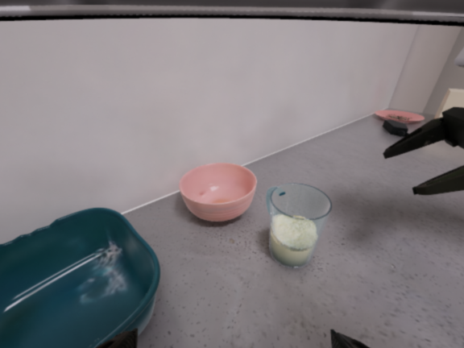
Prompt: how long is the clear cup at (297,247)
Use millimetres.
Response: 128

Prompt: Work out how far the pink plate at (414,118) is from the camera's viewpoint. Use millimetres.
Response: 993

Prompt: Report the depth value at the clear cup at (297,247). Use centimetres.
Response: 28

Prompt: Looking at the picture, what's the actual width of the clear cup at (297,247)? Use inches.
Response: 3

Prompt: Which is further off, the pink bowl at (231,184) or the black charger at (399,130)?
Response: black charger

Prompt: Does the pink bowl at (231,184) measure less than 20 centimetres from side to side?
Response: Yes

